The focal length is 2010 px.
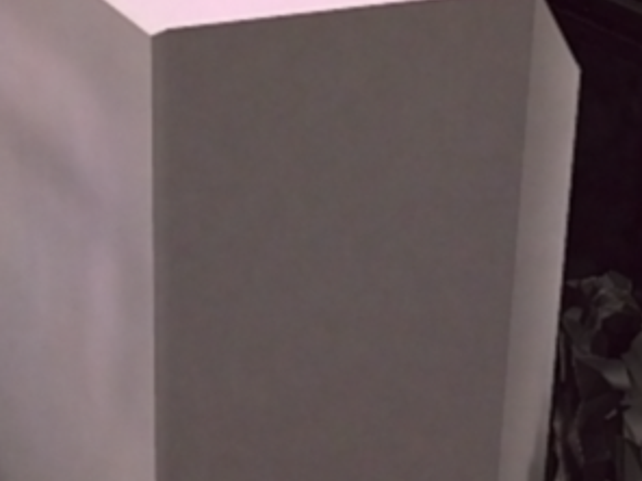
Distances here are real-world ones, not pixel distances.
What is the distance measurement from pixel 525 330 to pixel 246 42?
0.067 feet

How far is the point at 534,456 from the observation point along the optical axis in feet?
0.293

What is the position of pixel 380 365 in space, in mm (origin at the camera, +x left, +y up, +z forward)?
(-2, -5, 77)

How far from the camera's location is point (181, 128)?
0.069 m

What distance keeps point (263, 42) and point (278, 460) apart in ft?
0.055

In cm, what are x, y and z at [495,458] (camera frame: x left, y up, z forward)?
(-0.7, -0.9, 8.2)

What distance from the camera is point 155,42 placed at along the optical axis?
6.8 centimetres

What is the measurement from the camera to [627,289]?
0.298ft

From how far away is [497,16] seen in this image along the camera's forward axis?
0.074m

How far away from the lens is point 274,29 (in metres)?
0.070

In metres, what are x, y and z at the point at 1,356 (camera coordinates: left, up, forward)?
(0.014, -0.005, 0.089)

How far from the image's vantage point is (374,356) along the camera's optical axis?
0.253ft

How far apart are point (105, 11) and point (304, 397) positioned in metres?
0.017

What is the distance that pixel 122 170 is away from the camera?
72mm

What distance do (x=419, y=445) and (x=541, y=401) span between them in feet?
0.035

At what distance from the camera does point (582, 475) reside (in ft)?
0.301
